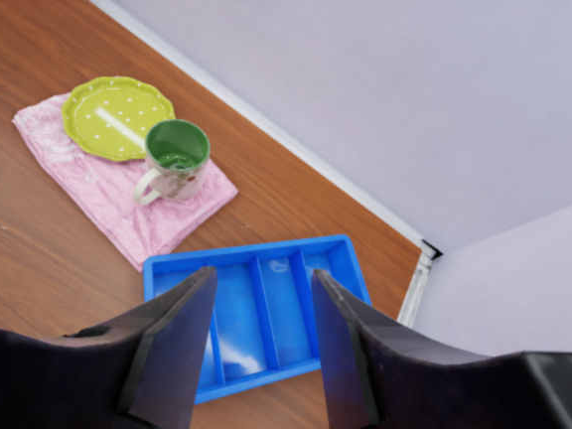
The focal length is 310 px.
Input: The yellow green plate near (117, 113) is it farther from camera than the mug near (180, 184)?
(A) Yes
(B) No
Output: (A) Yes
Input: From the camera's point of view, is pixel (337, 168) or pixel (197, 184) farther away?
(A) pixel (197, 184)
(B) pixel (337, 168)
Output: (B) pixel (337, 168)
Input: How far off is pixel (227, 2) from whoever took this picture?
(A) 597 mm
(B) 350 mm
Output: (A) 597 mm
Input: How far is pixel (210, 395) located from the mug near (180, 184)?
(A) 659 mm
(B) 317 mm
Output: (B) 317 mm
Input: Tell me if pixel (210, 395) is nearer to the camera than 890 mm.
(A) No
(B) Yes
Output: (B) Yes
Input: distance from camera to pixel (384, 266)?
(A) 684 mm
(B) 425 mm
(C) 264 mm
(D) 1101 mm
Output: (A) 684 mm
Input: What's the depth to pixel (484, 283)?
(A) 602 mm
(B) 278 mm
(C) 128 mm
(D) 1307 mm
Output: (A) 602 mm
